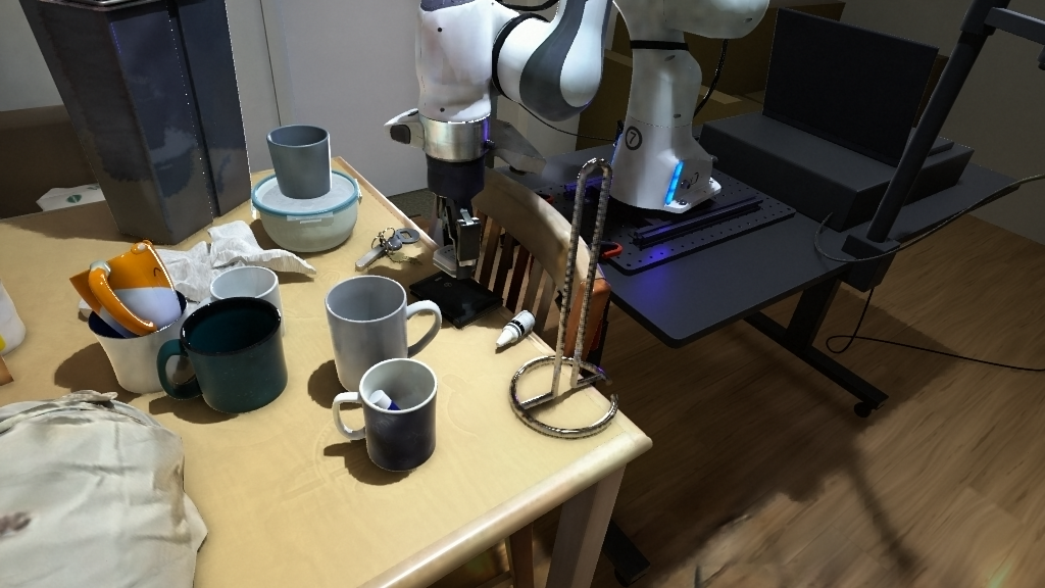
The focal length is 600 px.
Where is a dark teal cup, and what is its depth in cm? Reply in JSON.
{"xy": [249, 353], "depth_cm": 64.0}
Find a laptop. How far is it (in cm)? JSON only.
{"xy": [819, 54], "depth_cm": 122.0}
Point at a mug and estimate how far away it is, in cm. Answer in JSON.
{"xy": [401, 447], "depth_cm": 61.5}
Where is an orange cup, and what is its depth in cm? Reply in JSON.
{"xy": [134, 277], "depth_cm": 64.1}
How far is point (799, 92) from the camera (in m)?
1.30
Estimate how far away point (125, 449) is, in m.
0.53
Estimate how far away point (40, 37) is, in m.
0.78
